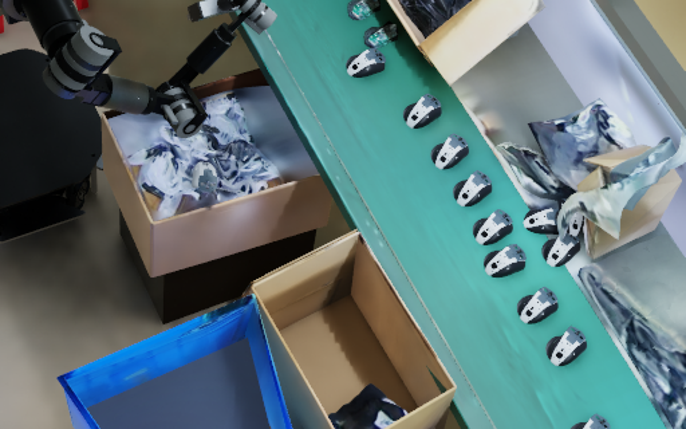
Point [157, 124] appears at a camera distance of 14.5 feet.
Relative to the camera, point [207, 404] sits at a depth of 12.8 feet.
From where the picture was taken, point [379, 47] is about 14.6 feet away.
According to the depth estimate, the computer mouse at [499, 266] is 13.4 feet from the camera.
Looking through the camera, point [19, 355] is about 15.3 feet away.
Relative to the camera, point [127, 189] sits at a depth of 14.3 feet.
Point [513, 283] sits 13.4 feet from the camera.
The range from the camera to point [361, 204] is 13.7 feet.
